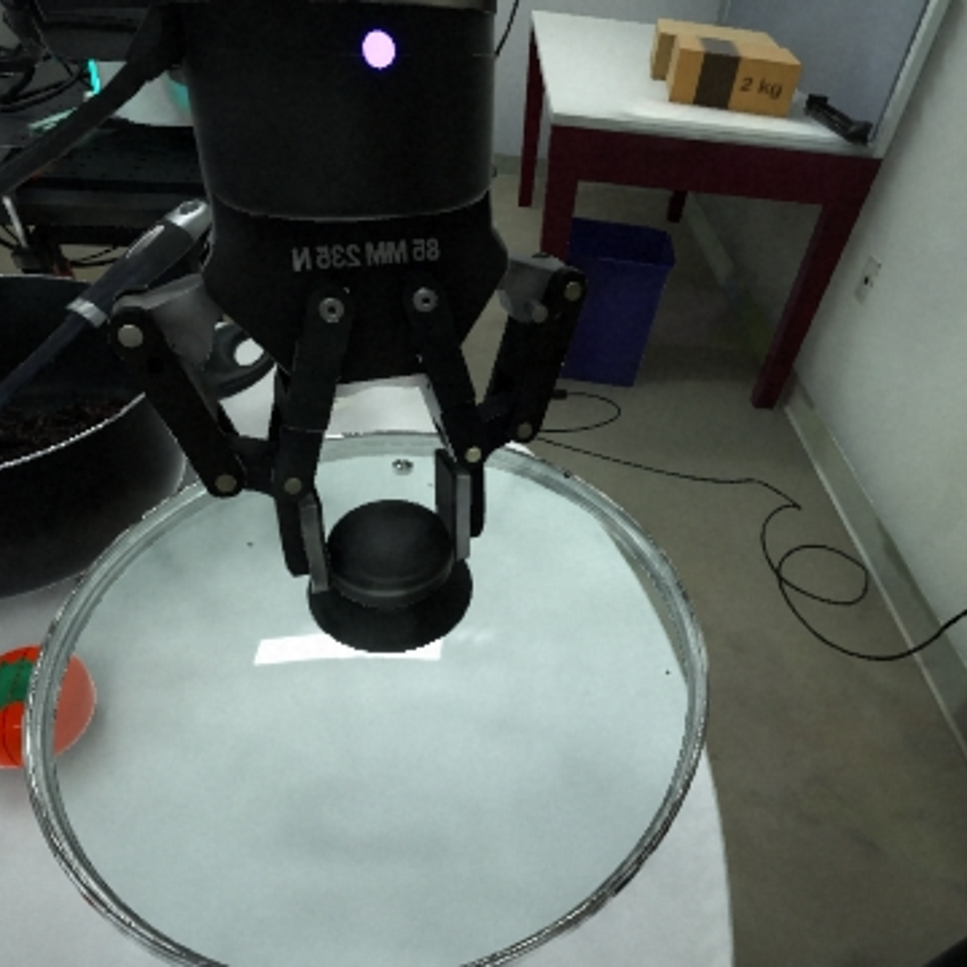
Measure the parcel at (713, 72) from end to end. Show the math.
Physical size ≈ 31.2 cm
Endpoints: (668, 66), (797, 85)
Size in pixels = √((797 - 668)² + (85 - 66)²) = 130 px
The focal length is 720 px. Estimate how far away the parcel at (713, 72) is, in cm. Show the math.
Distance from the camera = focal length · physical size / size in pixels = 720 · 31.2 / 130 = 172.8 cm
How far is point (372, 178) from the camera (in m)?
0.159
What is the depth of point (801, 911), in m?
1.040
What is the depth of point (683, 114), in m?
1.665
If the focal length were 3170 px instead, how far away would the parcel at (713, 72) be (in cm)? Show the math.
Distance from the camera = focal length · physical size / size in pixels = 3170 · 31.2 / 130 = 760.8 cm
